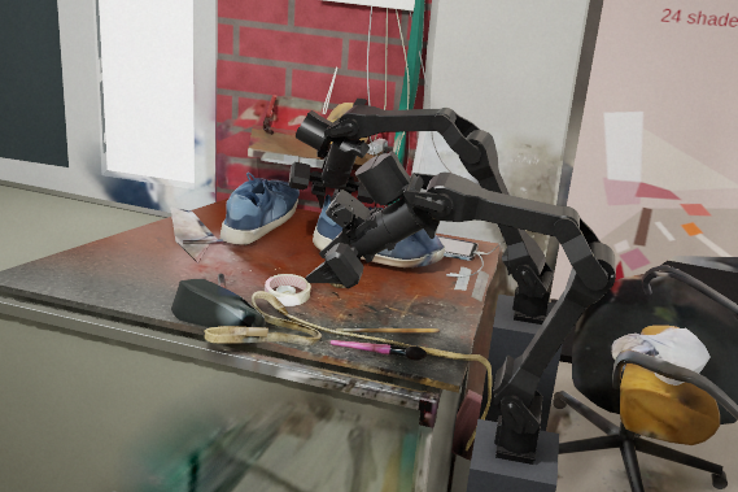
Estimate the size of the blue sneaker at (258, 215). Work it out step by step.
Physical span: about 15.0 cm
Edge pixels: (253, 241), (267, 180)
Apparent span = sqrt((267 - 253)^2 + (241 - 180)^2) = 63 px
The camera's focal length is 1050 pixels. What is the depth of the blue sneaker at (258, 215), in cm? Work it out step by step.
Distance = focal length * physical span / apparent span = 1050 * 15.0 / 63 = 250.0 cm
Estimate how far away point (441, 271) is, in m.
2.301
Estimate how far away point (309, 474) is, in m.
2.109
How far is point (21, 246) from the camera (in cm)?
235.8
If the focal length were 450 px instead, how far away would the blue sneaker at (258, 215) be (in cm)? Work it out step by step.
Distance = focal length * physical span / apparent span = 450 * 15.0 / 63 = 107.1 cm
